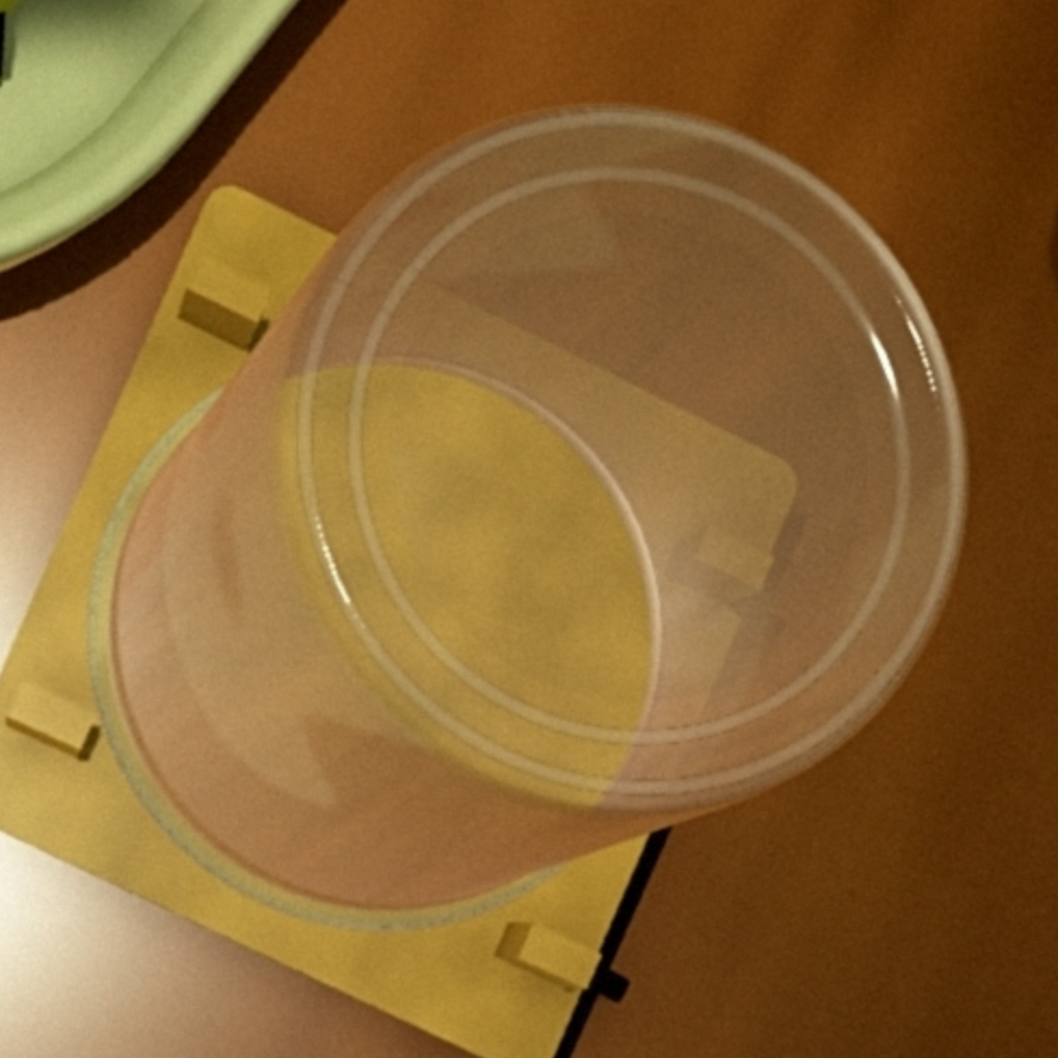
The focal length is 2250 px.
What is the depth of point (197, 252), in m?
0.363
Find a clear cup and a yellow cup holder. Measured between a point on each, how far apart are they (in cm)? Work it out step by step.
Clear cup: at (730, 438), depth ≈ 22.4 cm
Yellow cup holder: at (210, 316), depth ≈ 35.3 cm
Difference across the image ≈ 7.7 cm
Depth difference = 35.3 - 22.4 = 12.9 cm
Straight-line distance = √(difference across the image² + depth difference²) = √(7.7² + 12.9²) = 15.0 cm
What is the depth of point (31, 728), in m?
0.336
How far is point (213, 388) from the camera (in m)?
0.362
